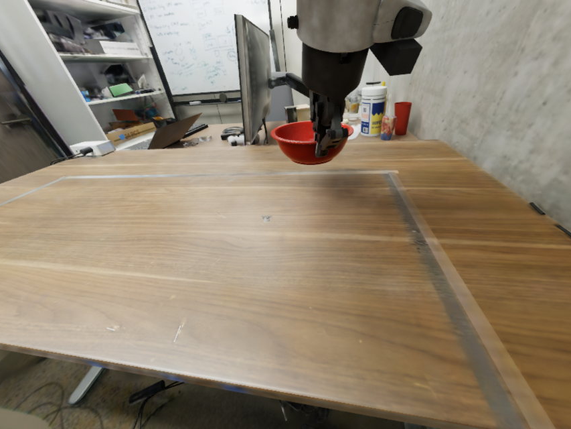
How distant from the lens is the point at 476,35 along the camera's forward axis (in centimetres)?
54.7

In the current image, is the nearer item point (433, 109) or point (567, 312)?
point (567, 312)

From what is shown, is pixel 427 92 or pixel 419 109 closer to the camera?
pixel 427 92

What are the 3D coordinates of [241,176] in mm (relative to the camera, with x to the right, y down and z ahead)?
(-124, -107, 601)

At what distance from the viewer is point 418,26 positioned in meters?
0.199

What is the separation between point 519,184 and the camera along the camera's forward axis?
0.399 meters

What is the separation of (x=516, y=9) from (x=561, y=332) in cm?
63.9

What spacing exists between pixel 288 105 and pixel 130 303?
1836 millimetres

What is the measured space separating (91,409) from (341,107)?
1476 millimetres

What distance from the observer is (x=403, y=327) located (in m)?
0.224

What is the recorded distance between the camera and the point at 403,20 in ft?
0.637

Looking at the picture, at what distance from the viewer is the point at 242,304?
0.890ft

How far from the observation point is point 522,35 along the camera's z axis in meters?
0.405

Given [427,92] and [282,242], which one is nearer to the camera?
[282,242]

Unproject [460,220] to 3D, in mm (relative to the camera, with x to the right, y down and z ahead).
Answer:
(310, 11, 352)

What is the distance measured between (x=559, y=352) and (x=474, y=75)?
26.65 inches

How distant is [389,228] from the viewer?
13.97 inches
